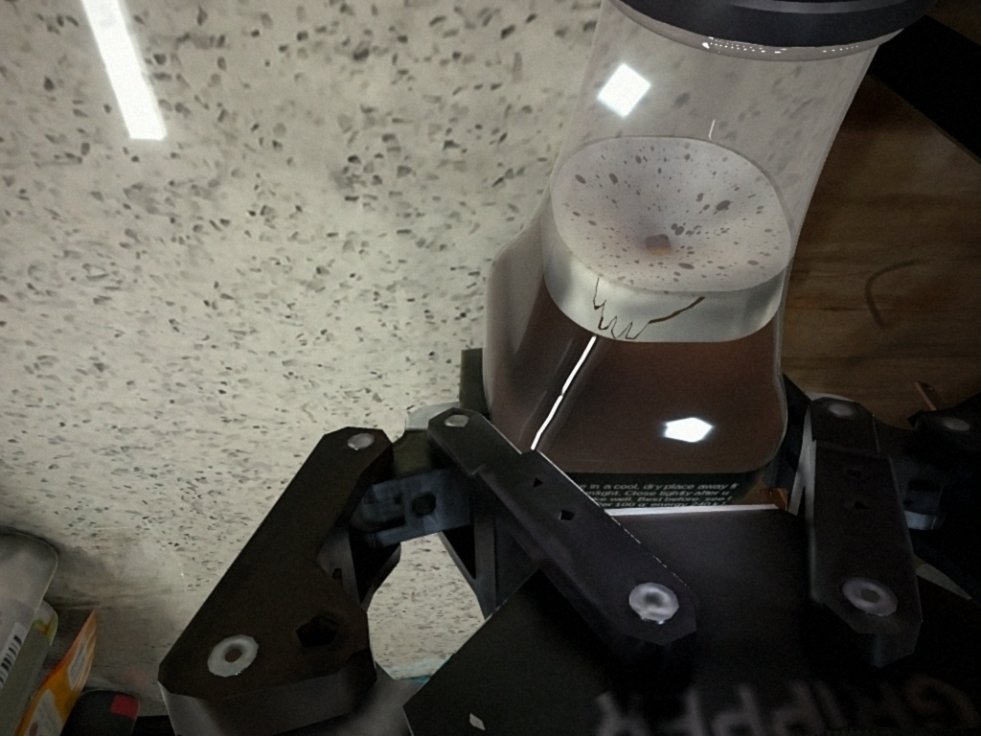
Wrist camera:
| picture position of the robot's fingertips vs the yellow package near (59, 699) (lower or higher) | Higher. |
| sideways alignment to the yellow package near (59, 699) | 27.1 centimetres to the left. |
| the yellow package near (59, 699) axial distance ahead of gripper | 8.7 centimetres. |
